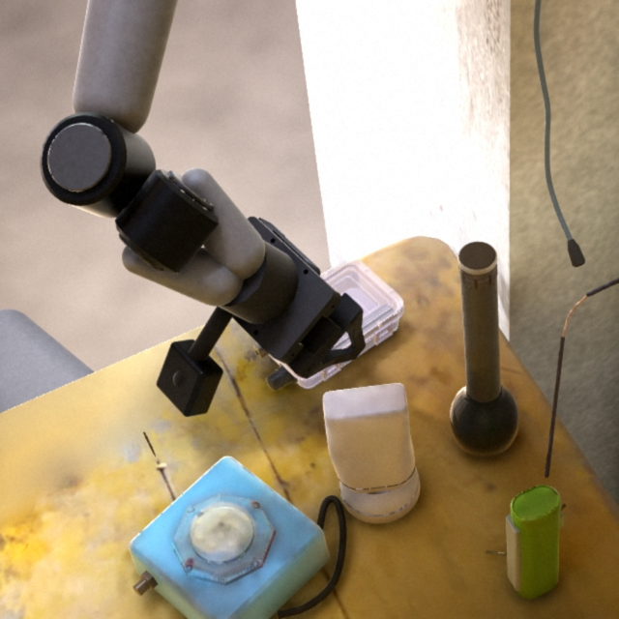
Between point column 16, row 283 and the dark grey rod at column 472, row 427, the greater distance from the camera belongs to point column 16, row 283.
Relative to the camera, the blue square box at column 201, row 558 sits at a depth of 1.2 metres.
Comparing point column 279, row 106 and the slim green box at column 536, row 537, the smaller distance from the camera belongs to the slim green box at column 536, row 537.
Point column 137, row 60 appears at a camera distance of 1.1 metres.
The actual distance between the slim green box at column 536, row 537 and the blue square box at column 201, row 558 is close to 0.2 metres.
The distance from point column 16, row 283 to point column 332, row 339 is 1.3 metres.
